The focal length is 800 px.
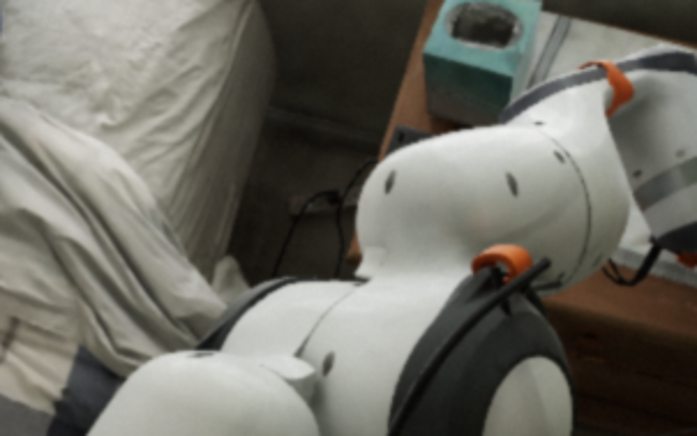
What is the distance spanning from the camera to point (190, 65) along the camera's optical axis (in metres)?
1.061

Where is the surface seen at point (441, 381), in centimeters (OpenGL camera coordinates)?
(4.0, -6.8, -33.1)

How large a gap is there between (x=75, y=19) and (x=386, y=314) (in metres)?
0.833

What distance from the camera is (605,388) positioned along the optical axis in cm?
127.9

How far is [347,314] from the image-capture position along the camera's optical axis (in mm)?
390

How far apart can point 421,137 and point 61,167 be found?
418 mm

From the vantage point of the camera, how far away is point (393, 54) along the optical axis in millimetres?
1396

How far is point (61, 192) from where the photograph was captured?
94.4cm

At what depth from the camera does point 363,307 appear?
0.389 m

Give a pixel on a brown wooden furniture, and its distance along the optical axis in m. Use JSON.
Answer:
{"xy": [605, 379], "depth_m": 1.234}

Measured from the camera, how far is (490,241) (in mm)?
409

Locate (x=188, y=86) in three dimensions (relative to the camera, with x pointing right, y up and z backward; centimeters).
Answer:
(-20.7, 17.2, -105.9)

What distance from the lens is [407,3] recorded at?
4.149ft

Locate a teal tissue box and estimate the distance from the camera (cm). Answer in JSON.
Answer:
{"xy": [458, 74], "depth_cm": 91.5}

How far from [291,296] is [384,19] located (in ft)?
3.172
